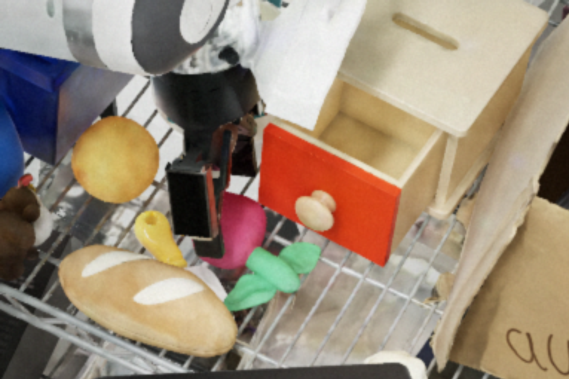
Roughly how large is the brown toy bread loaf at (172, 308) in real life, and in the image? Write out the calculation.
Physical span ≈ 14.1 cm
Edge pixels: (58, 270), (237, 330)
Span in the image = √((237 - 58)² + (330 - 270)²) = 189 px
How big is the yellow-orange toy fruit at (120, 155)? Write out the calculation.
Physical span ≈ 6.6 cm
Edge pixels: (86, 190), (146, 129)
Span in the image = √((146 - 86)² + (190 - 129)²) = 86 px
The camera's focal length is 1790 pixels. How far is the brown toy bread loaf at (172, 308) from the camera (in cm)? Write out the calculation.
Distance from the camera = focal length × physical span / span in the image = 1790 × 14.1 / 189 = 133.5 cm
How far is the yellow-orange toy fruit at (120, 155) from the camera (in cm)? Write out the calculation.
Distance from the camera = focal length × physical span / span in the image = 1790 × 6.6 / 86 = 137.4 cm
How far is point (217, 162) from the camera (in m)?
1.289
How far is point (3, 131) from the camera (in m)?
1.339
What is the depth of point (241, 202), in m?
1.364
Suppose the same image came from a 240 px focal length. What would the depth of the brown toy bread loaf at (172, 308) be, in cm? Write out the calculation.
Distance from the camera = focal length × physical span / span in the image = 240 × 14.1 / 189 = 17.9 cm
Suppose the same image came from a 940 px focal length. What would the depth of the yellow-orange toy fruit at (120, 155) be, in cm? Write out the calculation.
Distance from the camera = focal length × physical span / span in the image = 940 × 6.6 / 86 = 72.1 cm
